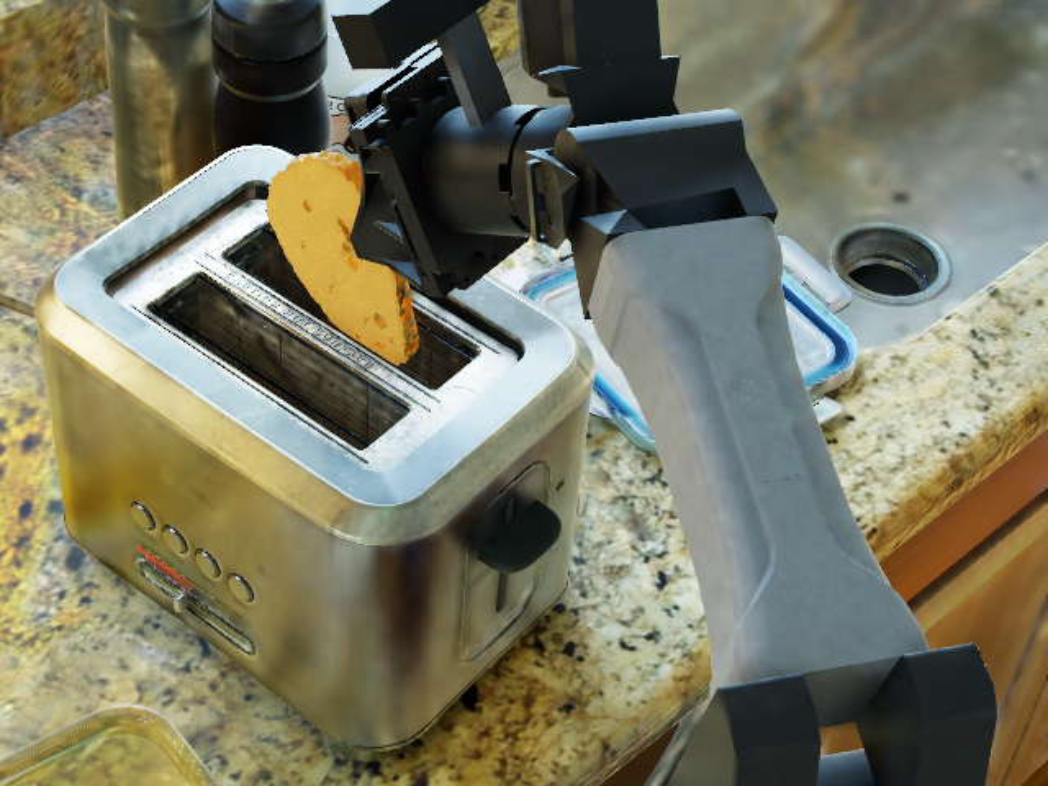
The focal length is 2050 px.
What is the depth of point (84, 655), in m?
1.128
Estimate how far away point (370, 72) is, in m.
1.297
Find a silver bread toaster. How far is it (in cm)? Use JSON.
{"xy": [356, 521], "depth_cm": 94.9}
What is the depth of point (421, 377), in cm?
109.5
